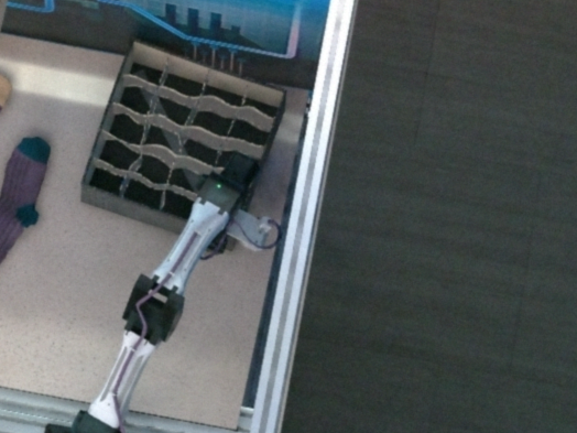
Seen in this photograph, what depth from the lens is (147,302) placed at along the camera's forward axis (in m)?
4.107

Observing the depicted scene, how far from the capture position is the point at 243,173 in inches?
165.48

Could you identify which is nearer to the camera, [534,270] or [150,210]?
[150,210]

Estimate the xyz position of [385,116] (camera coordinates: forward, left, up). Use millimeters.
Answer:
(5425, -229, 235)

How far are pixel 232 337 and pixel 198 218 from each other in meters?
0.399

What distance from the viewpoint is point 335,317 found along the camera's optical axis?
527.3 cm

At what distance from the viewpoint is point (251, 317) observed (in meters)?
4.445

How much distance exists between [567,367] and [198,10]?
4.742ft

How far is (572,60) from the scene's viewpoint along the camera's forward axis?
5493 mm

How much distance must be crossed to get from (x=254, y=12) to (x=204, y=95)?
1.119ft

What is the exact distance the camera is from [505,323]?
17.362ft

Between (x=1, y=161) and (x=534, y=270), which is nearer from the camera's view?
(x=1, y=161)

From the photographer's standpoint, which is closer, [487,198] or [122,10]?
[122,10]

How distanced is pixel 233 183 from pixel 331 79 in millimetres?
606

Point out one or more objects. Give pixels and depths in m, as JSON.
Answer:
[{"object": "purple sock", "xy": [4, 210], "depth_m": 4.467}]

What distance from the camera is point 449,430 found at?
17.094 ft

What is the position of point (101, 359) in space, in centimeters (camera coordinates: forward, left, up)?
(440.4, 35.5, -27.3)

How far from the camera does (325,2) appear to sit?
13.701 ft
